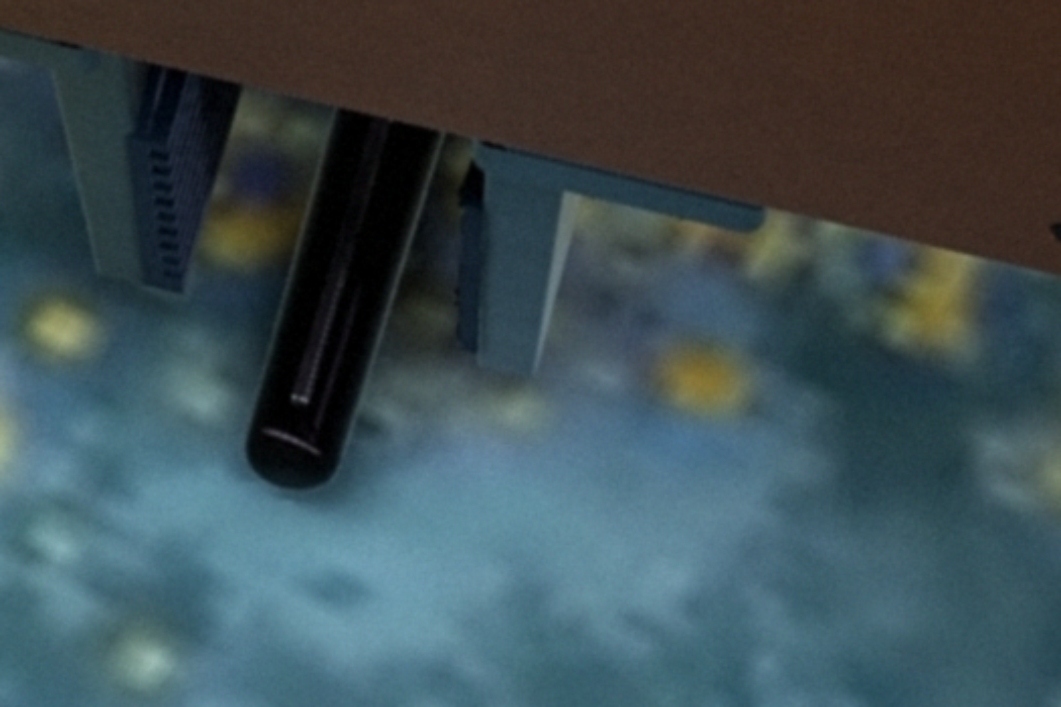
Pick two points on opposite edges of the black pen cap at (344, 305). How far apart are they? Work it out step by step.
Physical size ≈ 1.1 cm
Edges: (285, 289), (386, 317)
Size in pixels = √((386 - 285)² + (317 - 289)²) = 105 px
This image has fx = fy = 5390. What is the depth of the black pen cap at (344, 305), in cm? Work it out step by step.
Distance = focal length × physical size / size in pixels = 5390 × 1.1 / 105 = 56.5 cm
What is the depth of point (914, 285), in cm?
56.1
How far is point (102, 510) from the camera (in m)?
0.547
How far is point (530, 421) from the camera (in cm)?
55.3
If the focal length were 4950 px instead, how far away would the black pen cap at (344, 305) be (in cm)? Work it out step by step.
Distance = focal length × physical size / size in pixels = 4950 × 1.1 / 105 = 51.9 cm
